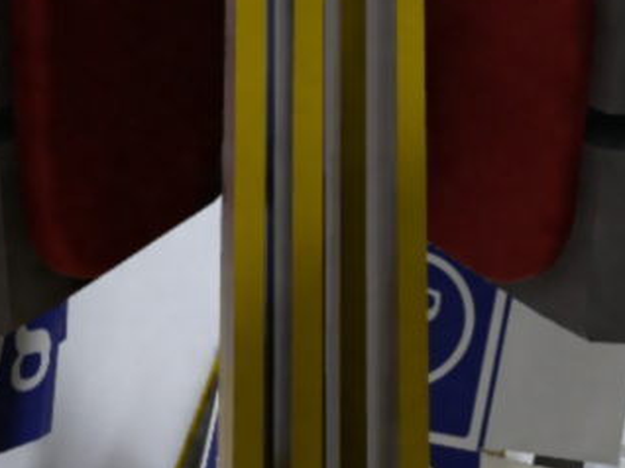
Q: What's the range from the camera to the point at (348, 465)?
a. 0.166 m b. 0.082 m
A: b
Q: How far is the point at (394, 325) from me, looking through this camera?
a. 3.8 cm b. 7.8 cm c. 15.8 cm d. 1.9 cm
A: b
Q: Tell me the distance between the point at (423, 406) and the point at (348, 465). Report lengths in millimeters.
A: 8 mm
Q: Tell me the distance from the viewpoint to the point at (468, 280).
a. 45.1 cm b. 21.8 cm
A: a
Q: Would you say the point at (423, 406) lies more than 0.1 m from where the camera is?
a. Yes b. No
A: b
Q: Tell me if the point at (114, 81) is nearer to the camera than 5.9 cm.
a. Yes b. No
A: b
